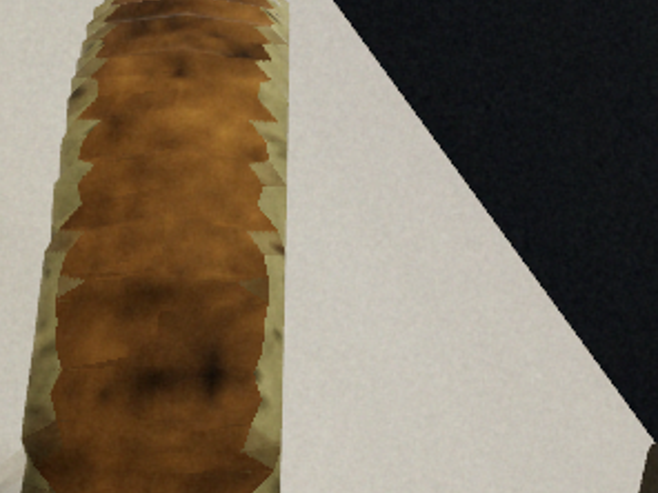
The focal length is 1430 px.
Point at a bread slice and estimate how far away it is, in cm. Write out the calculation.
Pixel: (150, 303)
Opposite edges: (31, 365), (282, 371)
Span in the image = √((282 − 31)² + (371 − 365)²) = 251 px
Actual span ≈ 2.0 cm
Distance from the camera = focal length × actual span / span in the image = 1430 × 2.0 / 251 = 11.4 cm
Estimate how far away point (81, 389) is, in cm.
11.3
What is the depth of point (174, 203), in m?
0.12
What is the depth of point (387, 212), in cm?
48.4
